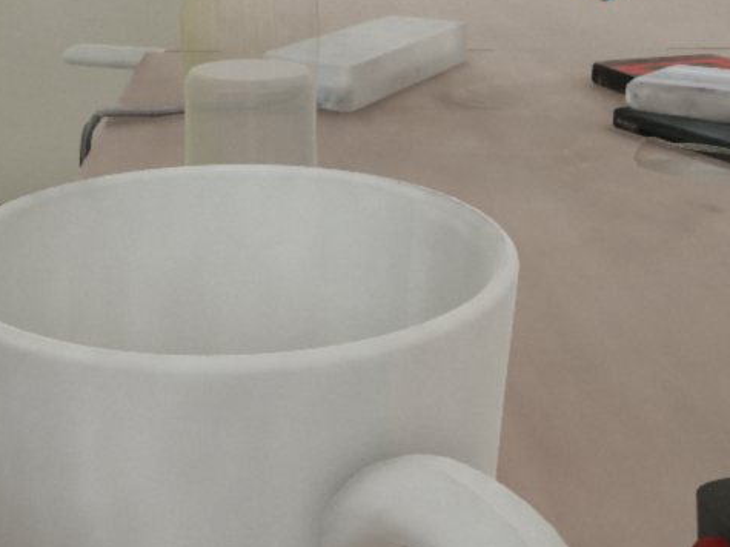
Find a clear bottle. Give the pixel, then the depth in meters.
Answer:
[260, 45], 0.453 meters

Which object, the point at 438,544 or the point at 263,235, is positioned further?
the point at 263,235

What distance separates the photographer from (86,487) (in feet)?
0.46

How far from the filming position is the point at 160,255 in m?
0.21

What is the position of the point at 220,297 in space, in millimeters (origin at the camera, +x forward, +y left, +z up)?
(216, 28, -5)

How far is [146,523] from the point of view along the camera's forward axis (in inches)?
5.48

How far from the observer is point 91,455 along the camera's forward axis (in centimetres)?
13.7

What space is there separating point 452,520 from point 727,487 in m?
0.04

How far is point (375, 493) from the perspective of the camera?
0.438 feet

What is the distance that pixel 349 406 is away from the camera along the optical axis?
0.451 ft

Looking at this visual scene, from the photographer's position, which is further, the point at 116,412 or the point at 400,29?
the point at 400,29

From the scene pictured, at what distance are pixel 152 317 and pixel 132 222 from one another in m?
0.02

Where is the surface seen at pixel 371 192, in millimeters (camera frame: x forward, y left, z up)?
(204, -1, 15)

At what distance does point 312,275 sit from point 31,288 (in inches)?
2.07

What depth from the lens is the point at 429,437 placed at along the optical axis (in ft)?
0.48

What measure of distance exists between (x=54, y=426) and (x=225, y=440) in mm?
22

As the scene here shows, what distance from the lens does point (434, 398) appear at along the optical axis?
0.14m
